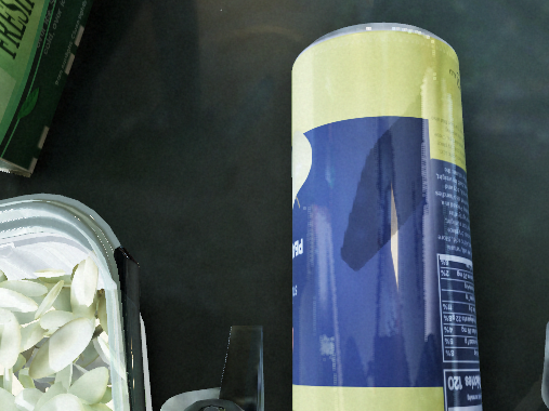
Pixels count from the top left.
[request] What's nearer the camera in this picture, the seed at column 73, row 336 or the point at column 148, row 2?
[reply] seed at column 73, row 336
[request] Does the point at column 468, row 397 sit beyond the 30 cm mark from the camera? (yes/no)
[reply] no
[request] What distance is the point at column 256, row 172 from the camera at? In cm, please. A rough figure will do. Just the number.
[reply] 26
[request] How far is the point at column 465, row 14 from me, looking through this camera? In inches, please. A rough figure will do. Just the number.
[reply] 10
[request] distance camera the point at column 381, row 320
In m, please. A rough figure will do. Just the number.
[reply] 0.18
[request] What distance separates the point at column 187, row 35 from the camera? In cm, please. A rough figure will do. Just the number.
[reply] 28
